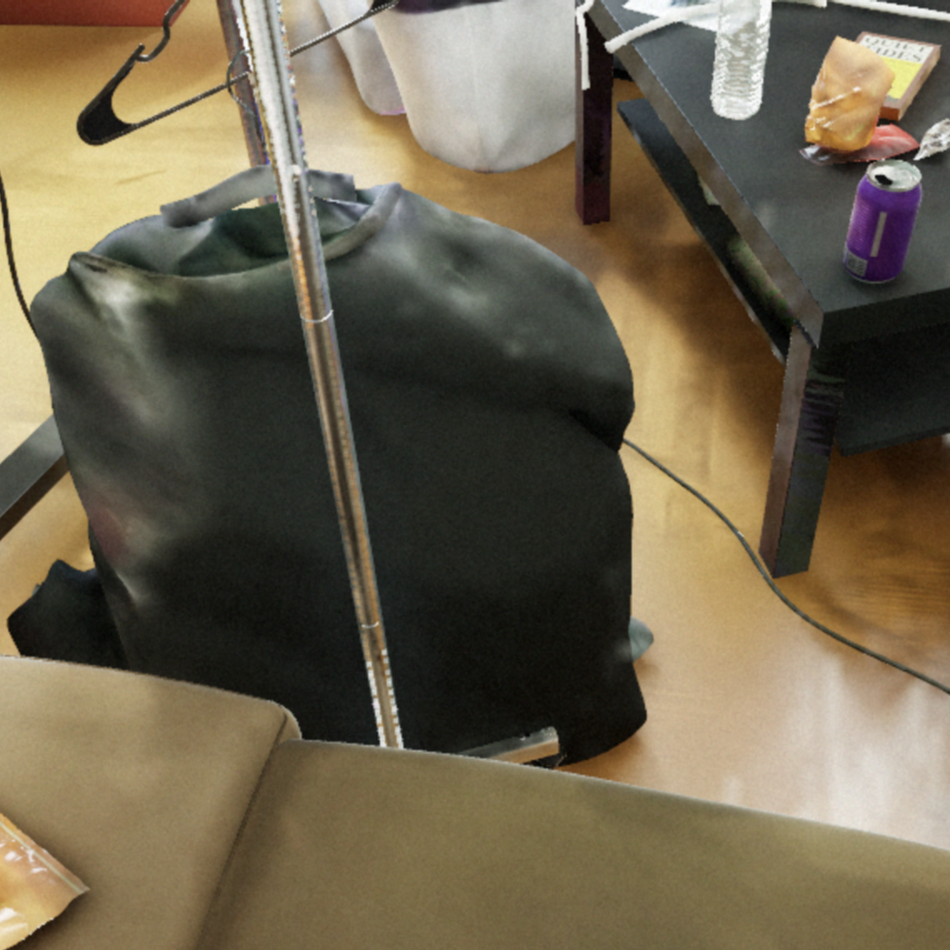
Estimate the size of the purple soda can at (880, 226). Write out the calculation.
True size ≈ 13.0 cm
Endpoints: (867, 283), (897, 160)
Size in pixels = √((897 − 867)² + (283 − 160)²) = 127 px
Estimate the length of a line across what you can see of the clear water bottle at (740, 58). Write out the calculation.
True size ≈ 6.2 cm
Endpoints: (715, 55), (764, 61)
Size in pixels = √((764 − 715)² + (61 − 55)²) = 49 px
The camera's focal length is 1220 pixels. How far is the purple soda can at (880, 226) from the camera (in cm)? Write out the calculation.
Distance = focal length × true size ÷ size in pixels = 1220 × 13.0 ÷ 127 = 124.9 cm
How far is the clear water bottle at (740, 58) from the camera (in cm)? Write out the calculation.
Distance = focal length × true size ÷ size in pixels = 1220 × 6.2 ÷ 49 = 154.4 cm
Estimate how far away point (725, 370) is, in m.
1.91
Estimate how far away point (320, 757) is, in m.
0.96
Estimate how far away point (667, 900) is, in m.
0.86
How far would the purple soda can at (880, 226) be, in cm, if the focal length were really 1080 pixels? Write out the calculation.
Distance = focal length × true size ÷ size in pixels = 1080 × 13.0 ÷ 127 = 110.6 cm
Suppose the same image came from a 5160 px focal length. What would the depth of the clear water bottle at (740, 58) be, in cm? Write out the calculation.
Distance = focal length × true size ÷ size in pixels = 5160 × 6.2 ÷ 49 = 652.9 cm
